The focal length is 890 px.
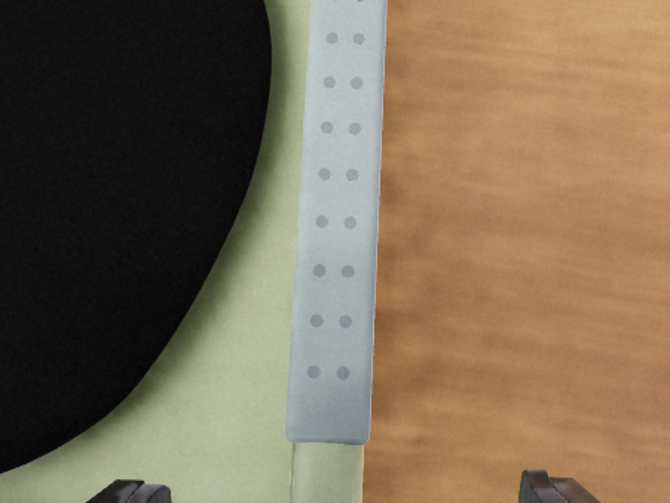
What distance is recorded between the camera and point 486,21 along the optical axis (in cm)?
21.0

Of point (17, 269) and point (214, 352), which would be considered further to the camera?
point (214, 352)

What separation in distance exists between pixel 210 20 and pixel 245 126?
0.082 ft

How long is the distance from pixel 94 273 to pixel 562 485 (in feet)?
0.383

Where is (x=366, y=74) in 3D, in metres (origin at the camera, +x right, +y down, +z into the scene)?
(0.004, -0.025, 0.124)

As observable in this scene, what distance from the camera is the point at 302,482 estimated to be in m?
0.115

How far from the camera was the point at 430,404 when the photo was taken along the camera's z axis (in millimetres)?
194

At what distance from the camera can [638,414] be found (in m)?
0.192

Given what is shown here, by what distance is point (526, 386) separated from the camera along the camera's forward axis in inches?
7.63

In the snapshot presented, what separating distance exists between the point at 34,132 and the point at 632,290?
13.1 cm

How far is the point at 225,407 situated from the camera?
19.4 centimetres

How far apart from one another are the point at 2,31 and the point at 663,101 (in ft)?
0.479

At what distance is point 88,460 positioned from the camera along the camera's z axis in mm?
193

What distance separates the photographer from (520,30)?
209 millimetres

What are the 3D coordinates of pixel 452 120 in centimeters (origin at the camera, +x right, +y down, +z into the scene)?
(2.7, -3.0, 20.6)

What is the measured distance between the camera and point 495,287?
0.198m

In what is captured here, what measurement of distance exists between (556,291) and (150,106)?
0.096 m

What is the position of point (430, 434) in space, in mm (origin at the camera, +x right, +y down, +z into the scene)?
(20, 39, 193)

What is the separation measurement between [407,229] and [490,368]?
36 millimetres
